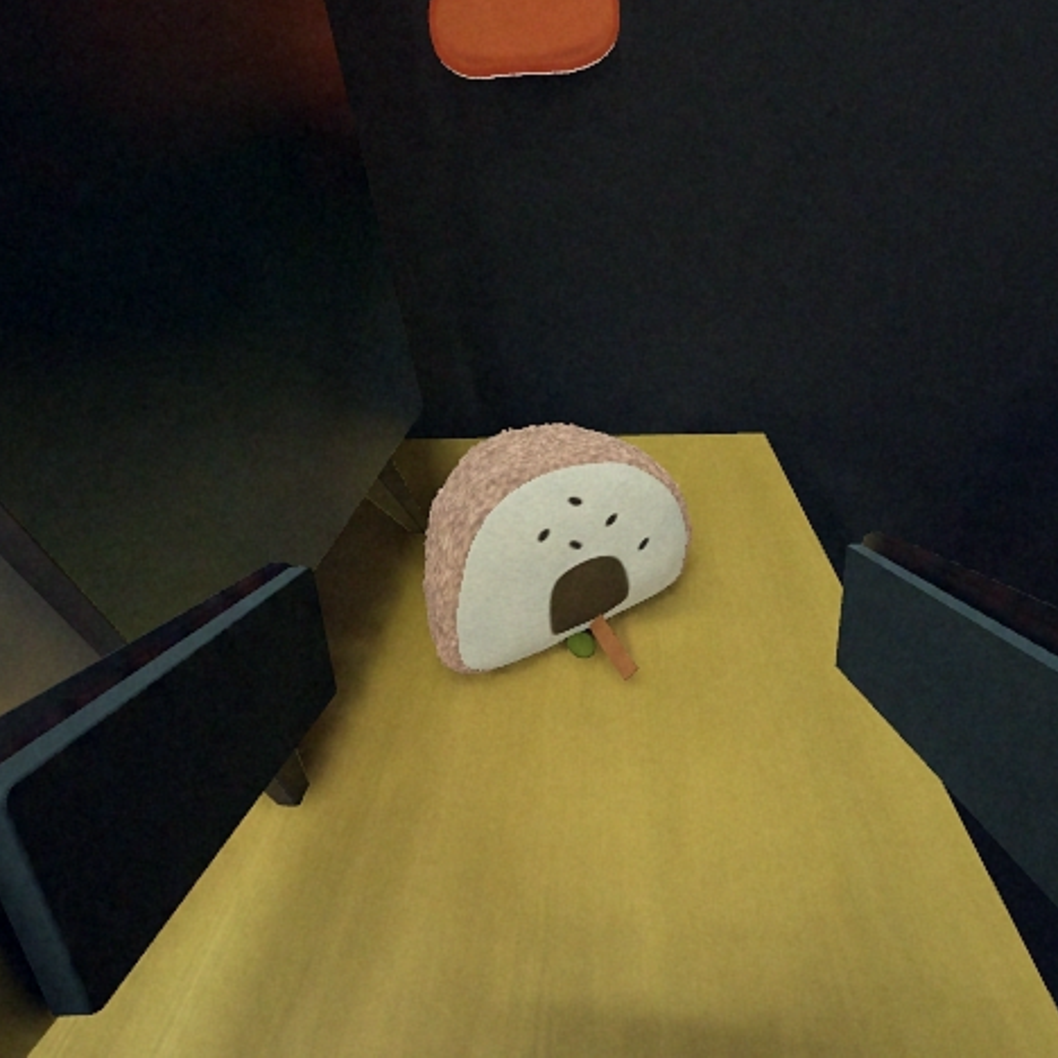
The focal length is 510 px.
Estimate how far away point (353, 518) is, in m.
0.53
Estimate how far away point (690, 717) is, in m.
0.34
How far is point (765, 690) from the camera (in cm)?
35.0
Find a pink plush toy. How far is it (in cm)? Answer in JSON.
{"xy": [523, 575], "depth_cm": 34.3}
